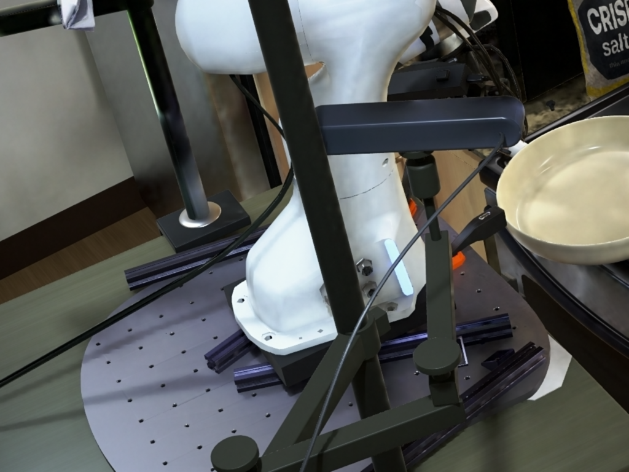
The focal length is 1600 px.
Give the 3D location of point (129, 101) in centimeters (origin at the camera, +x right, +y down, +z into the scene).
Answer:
(-42.8, -31.0, 368.8)

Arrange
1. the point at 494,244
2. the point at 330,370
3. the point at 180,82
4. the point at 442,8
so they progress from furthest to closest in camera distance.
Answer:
the point at 180,82 > the point at 442,8 > the point at 494,244 > the point at 330,370

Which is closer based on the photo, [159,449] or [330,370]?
[330,370]

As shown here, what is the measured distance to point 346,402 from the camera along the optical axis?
1.666 metres

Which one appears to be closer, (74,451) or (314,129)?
(314,129)

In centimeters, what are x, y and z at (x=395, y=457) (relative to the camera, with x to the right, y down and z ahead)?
(7.2, 19.7, 141.6)

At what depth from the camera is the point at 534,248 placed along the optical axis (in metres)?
2.180

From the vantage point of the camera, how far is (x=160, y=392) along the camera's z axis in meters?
1.744

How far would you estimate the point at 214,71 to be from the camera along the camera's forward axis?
1.565m

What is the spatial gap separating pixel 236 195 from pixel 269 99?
0.243 metres

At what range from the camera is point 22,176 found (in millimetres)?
3992

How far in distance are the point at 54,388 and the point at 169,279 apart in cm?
20.1

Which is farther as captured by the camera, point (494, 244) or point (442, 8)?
point (442, 8)

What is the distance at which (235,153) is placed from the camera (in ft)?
10.690

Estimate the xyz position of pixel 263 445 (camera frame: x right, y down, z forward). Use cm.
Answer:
(-5.3, 21.6, 164.0)

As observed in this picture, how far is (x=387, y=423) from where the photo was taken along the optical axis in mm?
1198

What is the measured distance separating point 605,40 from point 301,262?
1036 millimetres

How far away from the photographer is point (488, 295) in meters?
1.757

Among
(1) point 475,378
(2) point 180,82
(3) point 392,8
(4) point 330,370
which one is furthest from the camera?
(2) point 180,82

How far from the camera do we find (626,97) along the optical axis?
2.488 m

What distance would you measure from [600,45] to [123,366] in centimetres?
107.9

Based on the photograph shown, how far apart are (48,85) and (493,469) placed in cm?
257.3

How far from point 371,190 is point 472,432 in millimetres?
265
